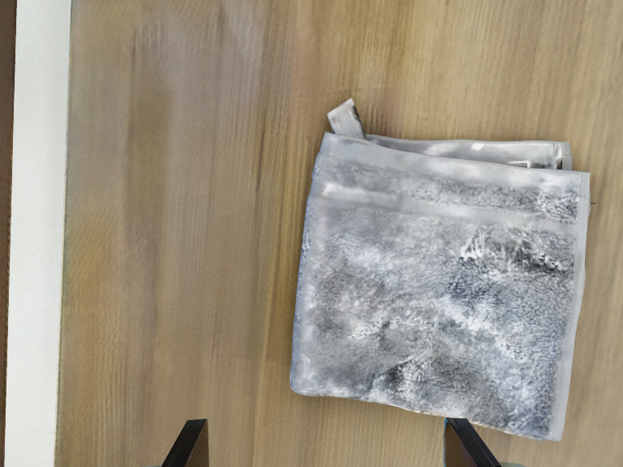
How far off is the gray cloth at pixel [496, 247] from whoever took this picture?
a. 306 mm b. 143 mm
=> a
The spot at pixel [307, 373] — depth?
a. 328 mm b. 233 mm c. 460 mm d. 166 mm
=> a
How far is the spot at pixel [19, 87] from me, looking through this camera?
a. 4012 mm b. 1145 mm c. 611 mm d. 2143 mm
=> b
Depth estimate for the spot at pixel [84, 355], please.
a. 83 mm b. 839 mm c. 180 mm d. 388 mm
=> d
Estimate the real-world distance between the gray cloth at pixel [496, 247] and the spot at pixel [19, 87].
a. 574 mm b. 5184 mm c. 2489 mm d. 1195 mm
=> d
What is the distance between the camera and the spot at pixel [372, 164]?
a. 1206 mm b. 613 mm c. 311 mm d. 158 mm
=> c
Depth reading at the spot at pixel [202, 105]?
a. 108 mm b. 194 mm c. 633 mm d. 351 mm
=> d
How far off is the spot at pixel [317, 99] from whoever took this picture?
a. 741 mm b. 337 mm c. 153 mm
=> b
